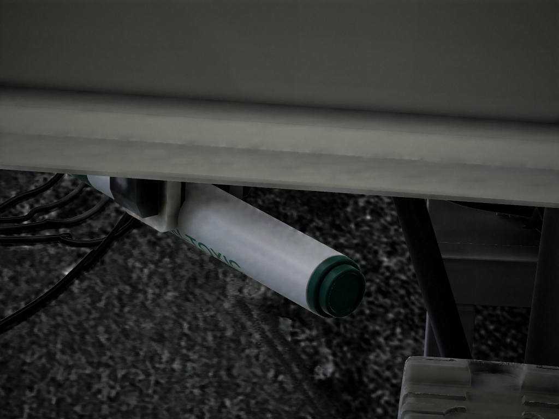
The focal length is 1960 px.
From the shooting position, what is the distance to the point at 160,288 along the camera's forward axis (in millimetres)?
1604

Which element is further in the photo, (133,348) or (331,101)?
(133,348)

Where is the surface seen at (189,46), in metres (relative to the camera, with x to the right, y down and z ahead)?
(-0.018, -0.033, 0.395)

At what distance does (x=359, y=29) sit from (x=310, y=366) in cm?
116.5

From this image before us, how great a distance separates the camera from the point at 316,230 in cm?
165.1

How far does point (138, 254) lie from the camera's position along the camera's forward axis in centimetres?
163.3

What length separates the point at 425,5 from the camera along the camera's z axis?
1.247 ft

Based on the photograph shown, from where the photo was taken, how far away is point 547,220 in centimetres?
106.3

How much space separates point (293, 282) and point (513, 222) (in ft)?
2.50

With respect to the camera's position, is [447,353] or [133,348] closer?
[447,353]

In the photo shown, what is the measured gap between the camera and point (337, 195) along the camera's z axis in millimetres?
1682

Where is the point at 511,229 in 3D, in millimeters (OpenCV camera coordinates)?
(148, 13, 1251)

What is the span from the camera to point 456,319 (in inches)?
45.26

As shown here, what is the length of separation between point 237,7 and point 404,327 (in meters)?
1.20

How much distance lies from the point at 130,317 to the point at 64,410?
108 millimetres

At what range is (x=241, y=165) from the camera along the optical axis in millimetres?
410

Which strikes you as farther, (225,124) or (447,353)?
(447,353)

